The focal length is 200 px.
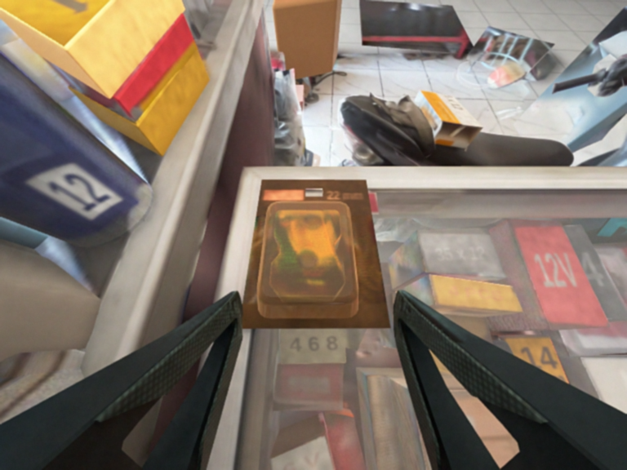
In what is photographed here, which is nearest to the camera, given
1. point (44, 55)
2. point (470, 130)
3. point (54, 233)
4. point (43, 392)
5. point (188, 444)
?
point (188, 444)

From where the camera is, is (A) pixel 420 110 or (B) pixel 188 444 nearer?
(B) pixel 188 444

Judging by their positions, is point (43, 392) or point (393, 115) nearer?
point (43, 392)

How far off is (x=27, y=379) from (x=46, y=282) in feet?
0.140

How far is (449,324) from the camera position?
0.216ft

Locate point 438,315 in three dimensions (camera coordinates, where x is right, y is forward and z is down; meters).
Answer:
(0.044, 0.072, 0.028)

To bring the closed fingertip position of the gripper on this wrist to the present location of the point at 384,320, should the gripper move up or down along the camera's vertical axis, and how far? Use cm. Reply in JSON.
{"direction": "down", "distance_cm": 1.9}

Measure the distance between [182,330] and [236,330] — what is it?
0.094 feet

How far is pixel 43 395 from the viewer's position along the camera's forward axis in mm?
85

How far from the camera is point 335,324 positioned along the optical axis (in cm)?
11.9

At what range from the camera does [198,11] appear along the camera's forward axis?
25.9 centimetres

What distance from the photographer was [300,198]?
0.163 meters

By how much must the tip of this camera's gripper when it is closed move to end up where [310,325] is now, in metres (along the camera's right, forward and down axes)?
(-0.003, 0.023, 0.021)

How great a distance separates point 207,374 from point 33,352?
3.20 inches

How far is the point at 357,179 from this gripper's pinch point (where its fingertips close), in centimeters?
11.6

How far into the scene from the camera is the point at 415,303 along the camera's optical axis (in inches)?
3.17

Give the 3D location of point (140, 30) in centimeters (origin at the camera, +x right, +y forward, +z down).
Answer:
(-12.2, 14.3, -14.4)

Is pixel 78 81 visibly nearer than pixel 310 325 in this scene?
No

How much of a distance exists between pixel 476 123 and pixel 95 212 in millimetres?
739

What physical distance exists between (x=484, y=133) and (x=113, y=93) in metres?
1.006

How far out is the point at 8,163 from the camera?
8.5 centimetres

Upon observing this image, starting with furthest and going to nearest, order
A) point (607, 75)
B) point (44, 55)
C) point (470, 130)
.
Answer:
point (607, 75) → point (470, 130) → point (44, 55)

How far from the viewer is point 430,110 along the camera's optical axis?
1.846ft

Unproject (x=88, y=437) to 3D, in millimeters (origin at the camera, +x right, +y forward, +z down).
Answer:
(-39, 35, 35)

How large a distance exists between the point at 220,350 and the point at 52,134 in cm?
12.5

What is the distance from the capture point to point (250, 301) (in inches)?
4.93

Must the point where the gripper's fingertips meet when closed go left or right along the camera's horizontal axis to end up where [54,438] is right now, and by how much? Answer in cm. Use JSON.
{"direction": "left", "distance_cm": 4.3}
